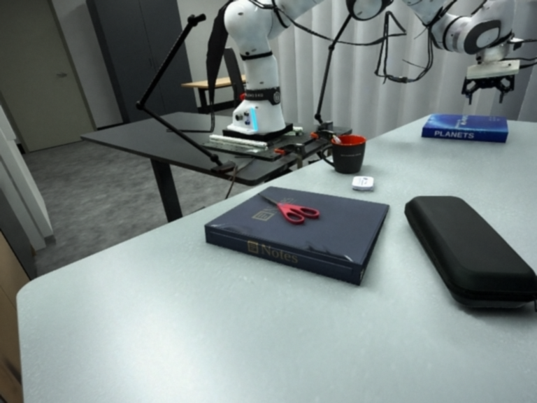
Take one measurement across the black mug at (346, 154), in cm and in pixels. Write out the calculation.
Actual size ≈ 11.3 cm
Endpoints: (320, 151), (364, 156)
Size in the image = sqrt((364 - 320)^2 + (156 - 151)^2) = 44 px
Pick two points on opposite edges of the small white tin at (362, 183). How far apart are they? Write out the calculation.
Actual size ≈ 4.7 cm
Endpoints: (352, 183), (373, 184)
Size in the image = sqrt((373 - 352)^2 + (184 - 183)^2) = 21 px
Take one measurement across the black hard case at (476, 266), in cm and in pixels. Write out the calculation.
Actual size ≈ 21.6 cm
Endpoints: (411, 199), (515, 307)
Size in the image = sqrt((515 - 411)^2 + (307 - 199)^2) = 150 px
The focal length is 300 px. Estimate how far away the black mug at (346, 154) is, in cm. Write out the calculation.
Distance from the camera = focal length * actual size / size in the image = 300 * 11.3 / 44 = 77.0 cm
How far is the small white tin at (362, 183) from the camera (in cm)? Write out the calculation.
Distance from the camera = focal length * actual size / size in the image = 300 * 4.7 / 21 = 67.1 cm
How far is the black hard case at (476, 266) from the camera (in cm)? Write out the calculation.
Distance from the camera = focal length * actual size / size in the image = 300 * 21.6 / 150 = 43.2 cm
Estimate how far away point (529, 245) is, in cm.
48.3
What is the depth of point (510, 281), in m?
0.353
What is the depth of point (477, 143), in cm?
92.9
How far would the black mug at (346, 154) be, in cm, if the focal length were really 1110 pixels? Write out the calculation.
Distance from the camera = focal length * actual size / size in the image = 1110 * 11.3 / 44 = 285.1 cm
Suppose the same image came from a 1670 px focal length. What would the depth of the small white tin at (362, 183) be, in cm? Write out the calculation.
Distance from the camera = focal length * actual size / size in the image = 1670 * 4.7 / 21 = 373.8 cm
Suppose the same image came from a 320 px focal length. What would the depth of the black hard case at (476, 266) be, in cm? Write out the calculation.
Distance from the camera = focal length * actual size / size in the image = 320 * 21.6 / 150 = 46.1 cm
